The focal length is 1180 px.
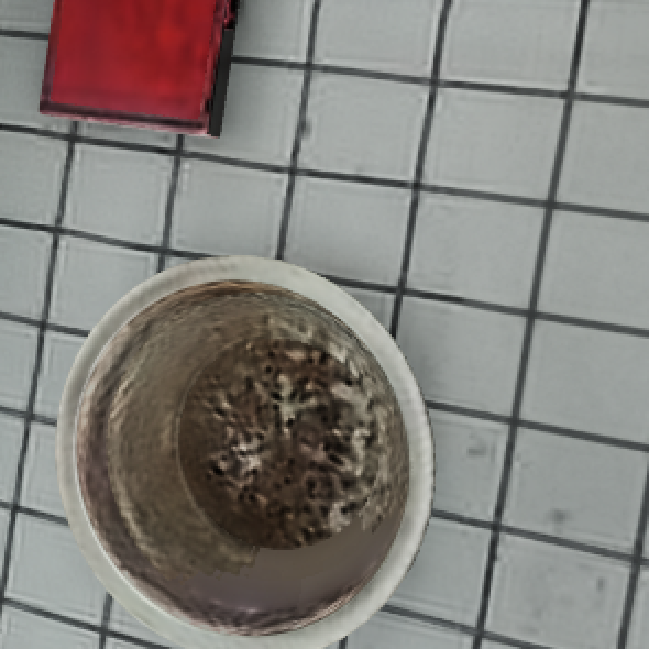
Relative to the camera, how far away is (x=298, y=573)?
426 millimetres

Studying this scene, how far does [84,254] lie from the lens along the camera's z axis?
46.3 centimetres

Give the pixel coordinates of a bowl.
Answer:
[315, 592]

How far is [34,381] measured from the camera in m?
0.472

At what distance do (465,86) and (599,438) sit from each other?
13.1 centimetres

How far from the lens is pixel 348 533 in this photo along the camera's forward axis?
426 mm

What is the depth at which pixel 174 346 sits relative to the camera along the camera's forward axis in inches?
16.92

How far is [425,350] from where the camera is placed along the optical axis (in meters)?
0.427

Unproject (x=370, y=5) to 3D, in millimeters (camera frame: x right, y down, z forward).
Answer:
(17, -117, 427)

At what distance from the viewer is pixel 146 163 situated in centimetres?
45.5

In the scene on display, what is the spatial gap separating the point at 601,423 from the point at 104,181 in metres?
0.208

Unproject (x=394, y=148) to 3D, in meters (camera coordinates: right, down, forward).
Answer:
(0.026, -0.064, 0.427)

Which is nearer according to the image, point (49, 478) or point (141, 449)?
point (141, 449)

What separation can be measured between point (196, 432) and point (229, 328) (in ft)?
0.141

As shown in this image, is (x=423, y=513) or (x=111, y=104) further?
(x=111, y=104)

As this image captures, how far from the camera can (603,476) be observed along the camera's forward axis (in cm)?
41.2

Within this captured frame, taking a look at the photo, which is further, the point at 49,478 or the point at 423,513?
the point at 49,478

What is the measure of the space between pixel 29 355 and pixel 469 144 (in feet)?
0.639
